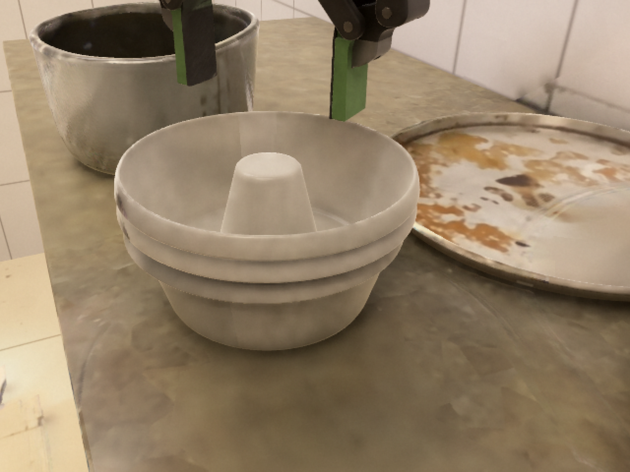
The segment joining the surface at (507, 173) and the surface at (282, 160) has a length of 0.30 m.
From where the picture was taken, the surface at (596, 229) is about 0.50 m away.
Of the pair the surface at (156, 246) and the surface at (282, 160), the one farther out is the surface at (282, 160).
